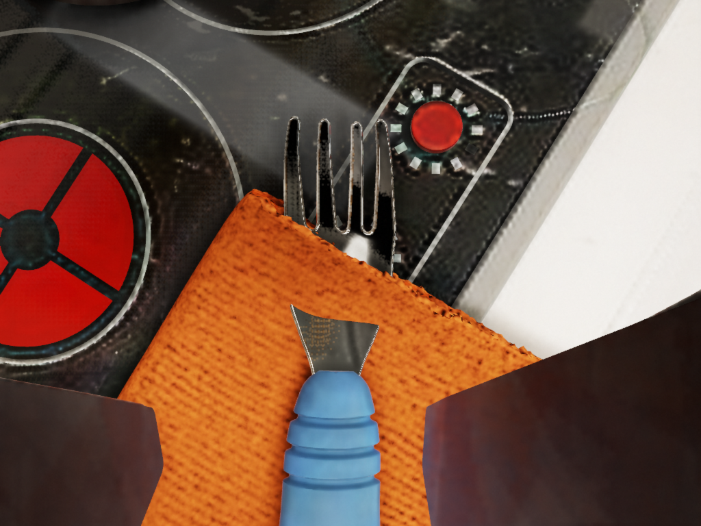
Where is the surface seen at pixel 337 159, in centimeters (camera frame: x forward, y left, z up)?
(14.1, 0.3, 2.5)

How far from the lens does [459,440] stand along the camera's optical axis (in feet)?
0.198

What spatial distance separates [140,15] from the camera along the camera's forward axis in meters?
0.146

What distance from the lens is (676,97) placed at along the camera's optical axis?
142mm

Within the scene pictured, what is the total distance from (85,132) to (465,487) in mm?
128

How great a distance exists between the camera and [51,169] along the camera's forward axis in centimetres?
14.4

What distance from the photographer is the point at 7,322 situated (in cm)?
14.1

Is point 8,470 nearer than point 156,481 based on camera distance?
Yes

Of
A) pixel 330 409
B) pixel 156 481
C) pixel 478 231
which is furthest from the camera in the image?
pixel 478 231

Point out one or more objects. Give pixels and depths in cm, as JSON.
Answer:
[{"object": "blue handled utensil", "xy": [345, 495], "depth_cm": 11.4}]

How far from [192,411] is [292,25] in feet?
0.313

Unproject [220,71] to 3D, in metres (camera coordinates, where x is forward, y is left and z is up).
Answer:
(0.144, 0.032, 0.048)

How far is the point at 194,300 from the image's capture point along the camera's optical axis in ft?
0.424

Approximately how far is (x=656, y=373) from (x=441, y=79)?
127 mm

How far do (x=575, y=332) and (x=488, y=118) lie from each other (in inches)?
2.20

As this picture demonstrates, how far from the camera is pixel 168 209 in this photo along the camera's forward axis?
5.58 inches

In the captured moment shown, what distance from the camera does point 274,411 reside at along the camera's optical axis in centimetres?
12.6

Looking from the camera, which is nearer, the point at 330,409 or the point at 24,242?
the point at 330,409
